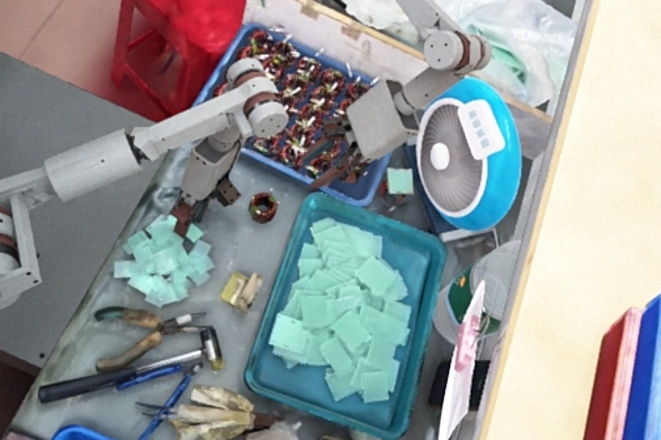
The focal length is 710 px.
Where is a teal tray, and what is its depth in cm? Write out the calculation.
Position in the image: (270, 372)
Opposite edges: (319, 416), (389, 218)
Size in pixels = sqrt((389 - 319)^2 + (416 - 218)^2) = 210 px
True size ≈ 33.4 cm
Distance from the camera = focal length * true size / size in pixels = 710 * 33.4 / 210 = 112.9 cm
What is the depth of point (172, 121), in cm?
83.7
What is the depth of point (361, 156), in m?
1.01
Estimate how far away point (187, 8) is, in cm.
161.7
